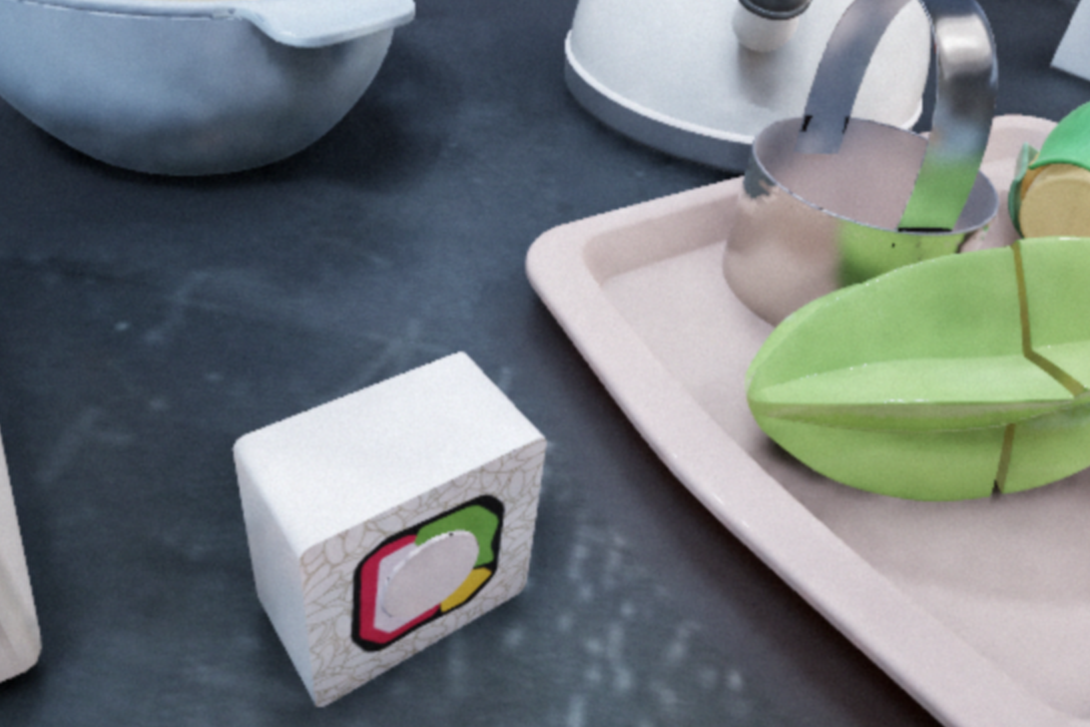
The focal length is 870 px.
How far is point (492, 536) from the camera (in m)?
0.127
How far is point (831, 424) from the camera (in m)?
0.157
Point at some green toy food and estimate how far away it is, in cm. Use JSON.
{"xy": [1029, 328], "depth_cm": 15.4}
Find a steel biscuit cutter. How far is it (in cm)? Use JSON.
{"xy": [861, 186], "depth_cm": 23.0}
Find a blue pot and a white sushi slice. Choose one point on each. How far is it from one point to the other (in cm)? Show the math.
Blue pot: at (166, 72), depth: about 19.6 cm
White sushi slice: at (354, 554), depth: about 10.9 cm
Gap across the image: about 10.2 cm
Depth gap = 19.6 - 10.9 = 8.7 cm
Straight-line distance = sqrt(gap across the image^2 + depth gap^2) = sqrt(10.2^2 + 8.7^2) = 13.4 cm
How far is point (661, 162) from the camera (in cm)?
26.9
